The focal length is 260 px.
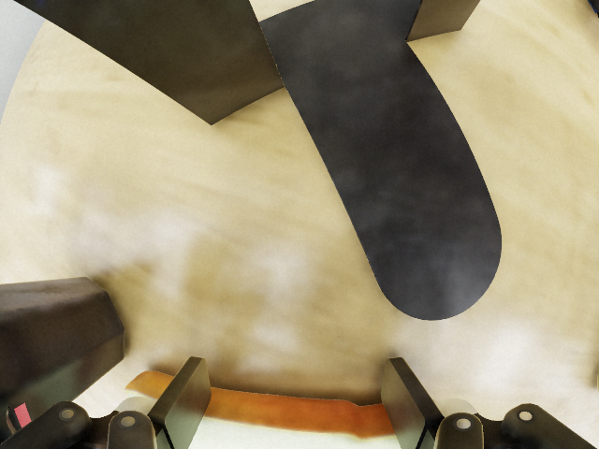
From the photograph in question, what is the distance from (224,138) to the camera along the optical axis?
3.65 inches

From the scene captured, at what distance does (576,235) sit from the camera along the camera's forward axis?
72 mm

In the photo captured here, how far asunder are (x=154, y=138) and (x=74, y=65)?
0.406 ft

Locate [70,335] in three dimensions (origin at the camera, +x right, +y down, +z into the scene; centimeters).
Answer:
(-9.3, 4.5, 6.9)

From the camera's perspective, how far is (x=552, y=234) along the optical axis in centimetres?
7.5

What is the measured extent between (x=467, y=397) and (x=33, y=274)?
0.284 metres

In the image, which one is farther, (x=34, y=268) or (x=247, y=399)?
(x=34, y=268)

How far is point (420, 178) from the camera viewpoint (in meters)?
0.081

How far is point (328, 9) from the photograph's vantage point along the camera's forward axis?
0.272ft

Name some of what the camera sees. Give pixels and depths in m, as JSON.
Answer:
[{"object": "black bookend", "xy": [381, 157], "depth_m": 0.083}]

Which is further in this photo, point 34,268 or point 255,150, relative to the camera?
point 34,268

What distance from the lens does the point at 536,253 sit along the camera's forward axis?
7.6cm

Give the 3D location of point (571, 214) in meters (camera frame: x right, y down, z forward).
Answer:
(0.127, -0.005, 0.072)

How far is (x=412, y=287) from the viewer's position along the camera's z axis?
0.083 meters

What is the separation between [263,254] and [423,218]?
0.190ft

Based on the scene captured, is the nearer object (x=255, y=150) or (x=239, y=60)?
(x=239, y=60)

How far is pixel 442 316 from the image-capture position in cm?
8.1

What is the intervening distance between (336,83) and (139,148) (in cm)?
8.9
